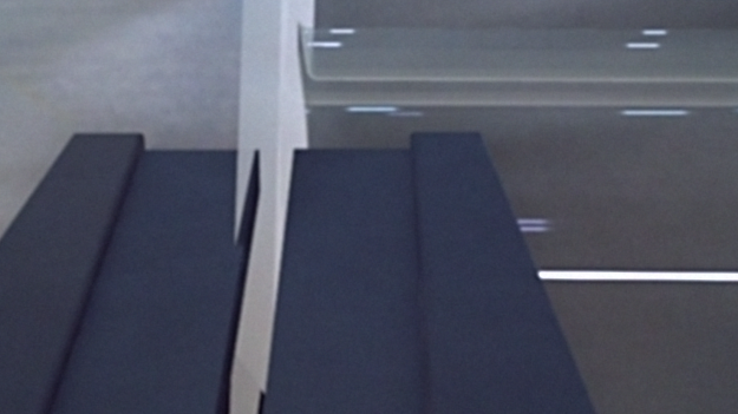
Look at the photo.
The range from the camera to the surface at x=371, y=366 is 0.079 m.
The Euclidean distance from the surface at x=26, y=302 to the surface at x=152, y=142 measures 0.067 m.
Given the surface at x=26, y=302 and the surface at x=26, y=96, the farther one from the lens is the surface at x=26, y=96.
